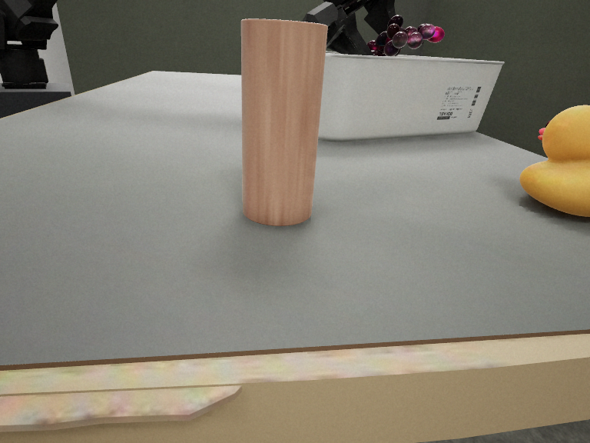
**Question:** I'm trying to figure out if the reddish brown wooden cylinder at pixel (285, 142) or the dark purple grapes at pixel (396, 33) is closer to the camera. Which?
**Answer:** The reddish brown wooden cylinder

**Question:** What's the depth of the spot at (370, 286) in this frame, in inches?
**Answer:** Approx. 6.3 inches

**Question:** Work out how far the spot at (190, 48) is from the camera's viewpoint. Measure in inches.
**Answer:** Approx. 74.7 inches

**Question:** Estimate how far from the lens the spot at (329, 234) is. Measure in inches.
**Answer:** Approx. 7.9 inches

